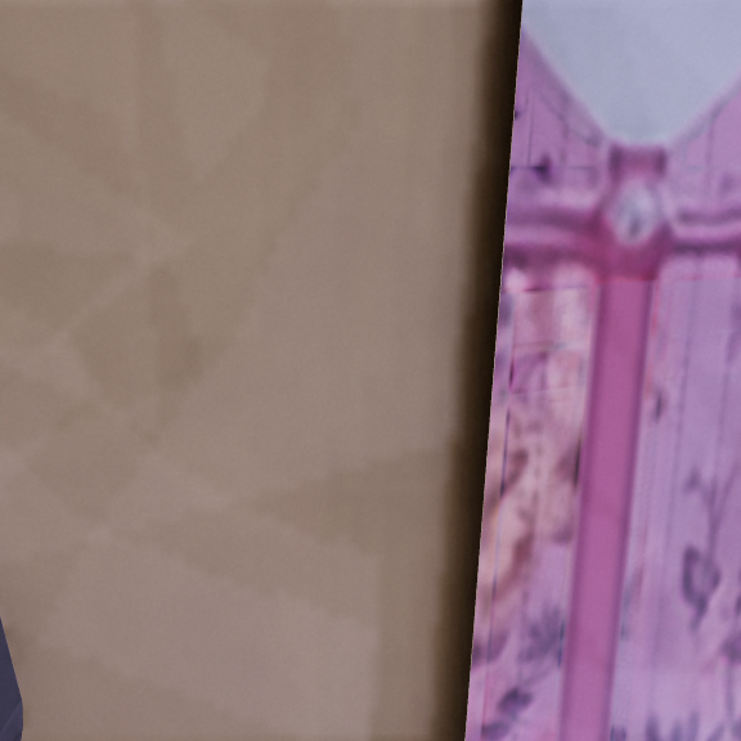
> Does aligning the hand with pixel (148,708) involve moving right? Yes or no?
No
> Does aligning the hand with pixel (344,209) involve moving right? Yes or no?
No
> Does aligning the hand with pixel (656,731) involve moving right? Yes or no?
Yes
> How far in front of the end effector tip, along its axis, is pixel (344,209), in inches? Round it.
3 in
